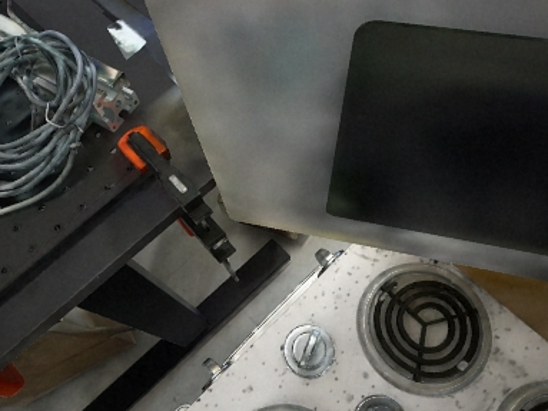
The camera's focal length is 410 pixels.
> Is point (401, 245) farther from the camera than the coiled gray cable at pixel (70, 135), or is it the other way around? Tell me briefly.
Probably the coiled gray cable at pixel (70, 135).
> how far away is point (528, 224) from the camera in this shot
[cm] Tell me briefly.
15.5 cm from the camera.
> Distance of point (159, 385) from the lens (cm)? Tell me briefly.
Roughly 92.8 cm from the viewpoint.
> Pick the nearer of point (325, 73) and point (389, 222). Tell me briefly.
Point (325, 73), by the look of it.
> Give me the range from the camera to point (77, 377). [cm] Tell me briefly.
It's about 94.5 cm away.
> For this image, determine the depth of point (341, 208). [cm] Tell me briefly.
Around 18.0 cm.
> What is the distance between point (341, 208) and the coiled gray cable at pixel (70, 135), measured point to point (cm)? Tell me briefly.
~24.6 cm
